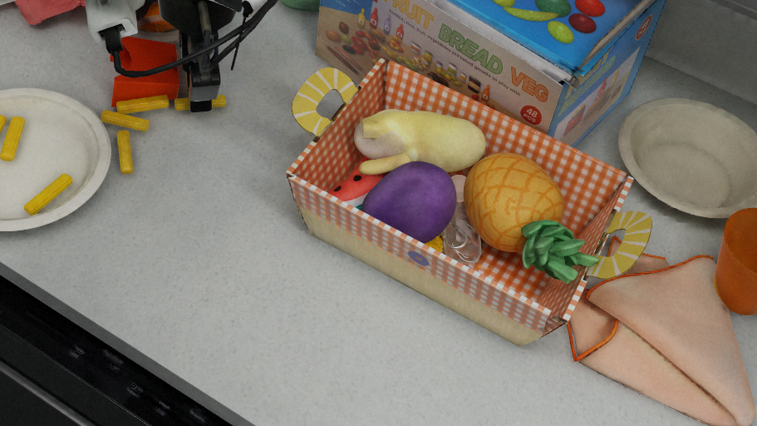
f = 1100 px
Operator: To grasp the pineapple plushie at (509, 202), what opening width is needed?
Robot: 3.1 inches
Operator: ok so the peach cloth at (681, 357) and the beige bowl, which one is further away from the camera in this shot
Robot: The beige bowl
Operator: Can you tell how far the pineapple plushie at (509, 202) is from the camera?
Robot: 38.2 inches
